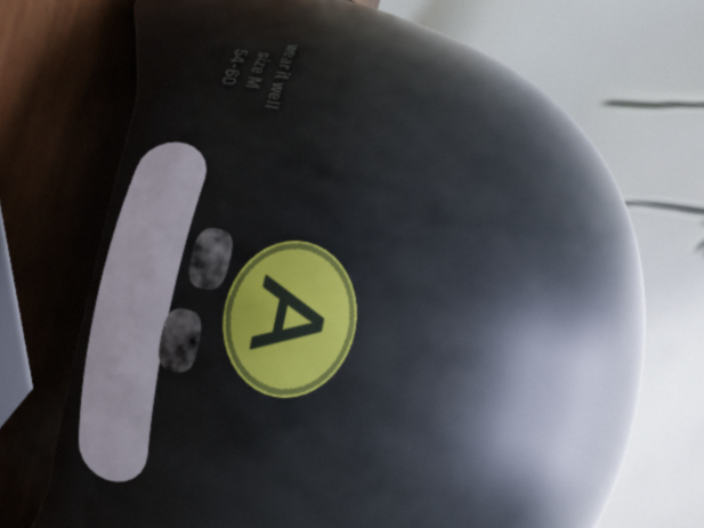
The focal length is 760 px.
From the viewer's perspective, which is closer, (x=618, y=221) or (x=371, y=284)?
(x=371, y=284)

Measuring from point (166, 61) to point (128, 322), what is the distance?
6.0 centimetres

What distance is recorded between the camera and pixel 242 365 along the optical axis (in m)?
0.143

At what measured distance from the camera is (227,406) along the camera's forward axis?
0.471ft

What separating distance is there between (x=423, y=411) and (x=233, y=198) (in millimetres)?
56

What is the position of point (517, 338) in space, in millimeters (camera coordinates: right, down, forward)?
(34, 15, 155)

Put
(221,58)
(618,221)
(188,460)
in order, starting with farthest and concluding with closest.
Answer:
(618,221)
(221,58)
(188,460)

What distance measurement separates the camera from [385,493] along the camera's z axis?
149 millimetres

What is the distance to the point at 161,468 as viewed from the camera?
147 mm

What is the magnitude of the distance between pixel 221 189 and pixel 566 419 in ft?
0.288

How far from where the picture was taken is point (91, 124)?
0.631 ft

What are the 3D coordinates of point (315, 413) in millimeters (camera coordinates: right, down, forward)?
(-7, 28, 144)

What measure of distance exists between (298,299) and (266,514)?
43 millimetres

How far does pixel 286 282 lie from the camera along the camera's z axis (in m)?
0.144

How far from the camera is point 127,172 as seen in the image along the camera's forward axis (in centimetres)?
15.3

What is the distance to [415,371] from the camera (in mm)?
147

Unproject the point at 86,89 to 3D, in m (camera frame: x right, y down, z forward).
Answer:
(-0.066, -0.043, 0.187)

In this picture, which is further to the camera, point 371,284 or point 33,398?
point 33,398

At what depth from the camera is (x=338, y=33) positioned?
180 mm

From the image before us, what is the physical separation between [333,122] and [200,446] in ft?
0.231

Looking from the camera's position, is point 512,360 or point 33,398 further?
point 33,398

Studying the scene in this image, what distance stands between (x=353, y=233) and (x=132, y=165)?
4.7 cm

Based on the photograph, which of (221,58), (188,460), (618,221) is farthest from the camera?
(618,221)
